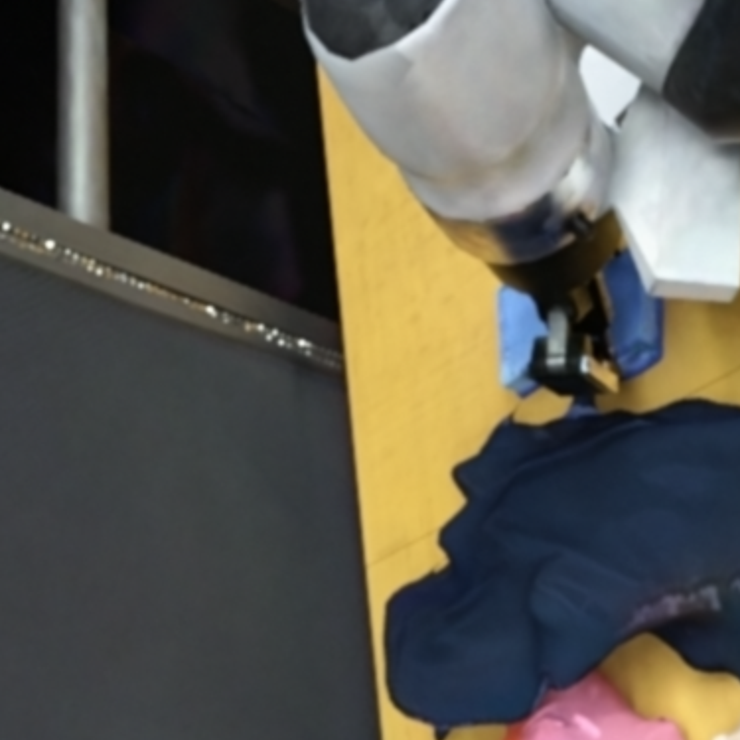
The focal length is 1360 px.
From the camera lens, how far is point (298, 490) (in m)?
0.983

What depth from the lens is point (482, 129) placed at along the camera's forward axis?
53.3 cm

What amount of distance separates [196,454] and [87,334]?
108 mm

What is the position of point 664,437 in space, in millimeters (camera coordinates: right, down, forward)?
(143, 33, 661)

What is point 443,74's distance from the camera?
1.650ft

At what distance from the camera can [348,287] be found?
1.025 meters

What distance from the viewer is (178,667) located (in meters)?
0.839

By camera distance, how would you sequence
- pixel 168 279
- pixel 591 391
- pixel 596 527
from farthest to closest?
pixel 168 279
pixel 591 391
pixel 596 527

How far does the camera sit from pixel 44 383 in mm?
873

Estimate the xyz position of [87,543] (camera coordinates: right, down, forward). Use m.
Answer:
(-0.175, 0.107, 0.838)

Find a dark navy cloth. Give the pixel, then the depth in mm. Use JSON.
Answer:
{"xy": [636, 514], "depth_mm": 662}

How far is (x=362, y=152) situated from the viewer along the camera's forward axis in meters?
1.061

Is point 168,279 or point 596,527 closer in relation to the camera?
point 596,527

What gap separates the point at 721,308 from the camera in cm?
74.9

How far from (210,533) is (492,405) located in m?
0.209

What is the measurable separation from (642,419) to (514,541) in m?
0.093

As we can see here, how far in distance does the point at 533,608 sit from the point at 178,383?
37.8 cm
